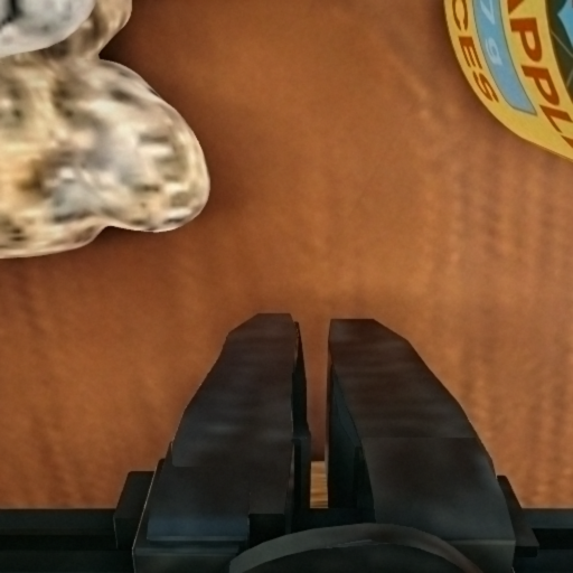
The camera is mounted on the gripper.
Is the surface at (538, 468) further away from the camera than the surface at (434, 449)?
Yep.

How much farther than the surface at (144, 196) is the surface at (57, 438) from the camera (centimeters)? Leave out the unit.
5.0

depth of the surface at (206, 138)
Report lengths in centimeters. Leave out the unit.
11.8

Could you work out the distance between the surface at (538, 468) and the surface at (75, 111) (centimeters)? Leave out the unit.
12.0

